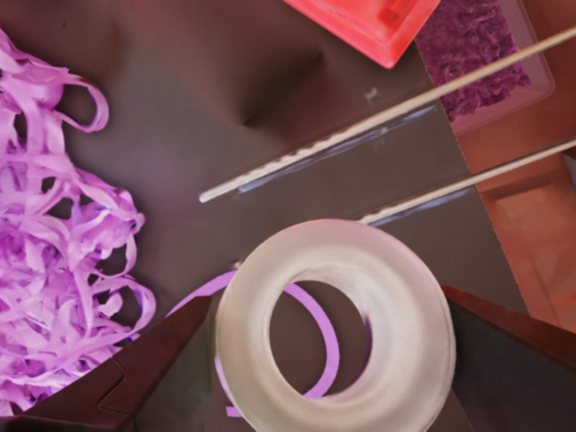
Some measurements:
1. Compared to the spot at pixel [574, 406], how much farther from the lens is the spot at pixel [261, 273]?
around 1.4 inches
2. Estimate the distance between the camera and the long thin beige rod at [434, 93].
around 9.4 inches
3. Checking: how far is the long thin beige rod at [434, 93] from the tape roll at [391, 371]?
around 7.0 inches
